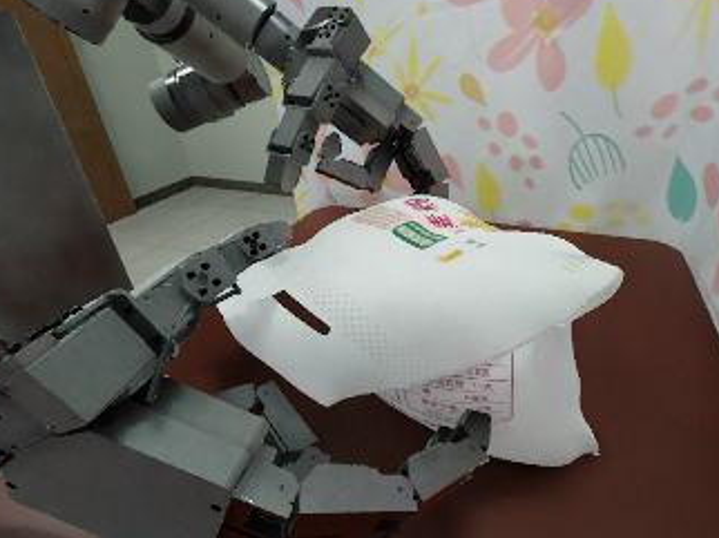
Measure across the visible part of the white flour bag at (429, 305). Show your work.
Actual size ~ 17.0 cm
Opposite edges: (398, 410), (459, 206)
Size in pixels = sqrt((459 - 398)**2 + (410 - 206)**2) = 213 px
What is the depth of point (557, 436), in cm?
28.5
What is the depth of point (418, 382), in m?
0.248
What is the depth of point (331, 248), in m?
0.304
